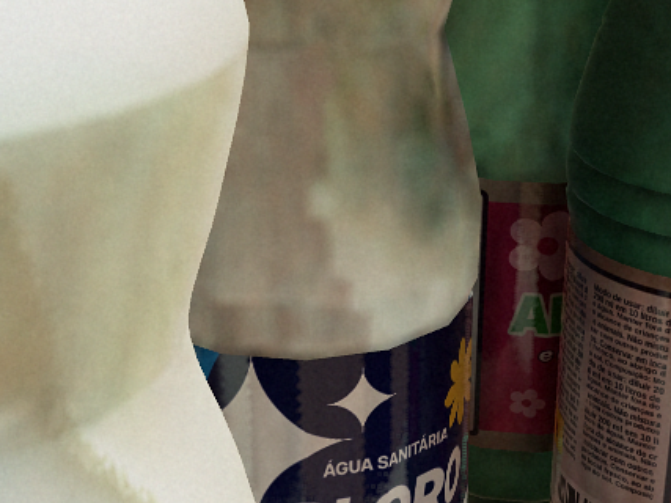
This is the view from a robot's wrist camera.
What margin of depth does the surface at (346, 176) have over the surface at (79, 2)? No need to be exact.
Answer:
15 cm.
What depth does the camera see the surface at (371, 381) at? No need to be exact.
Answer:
27 cm.
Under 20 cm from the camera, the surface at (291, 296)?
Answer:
No.
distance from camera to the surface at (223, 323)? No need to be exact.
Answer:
26 cm.
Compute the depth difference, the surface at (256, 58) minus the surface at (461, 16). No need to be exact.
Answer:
-11 cm.
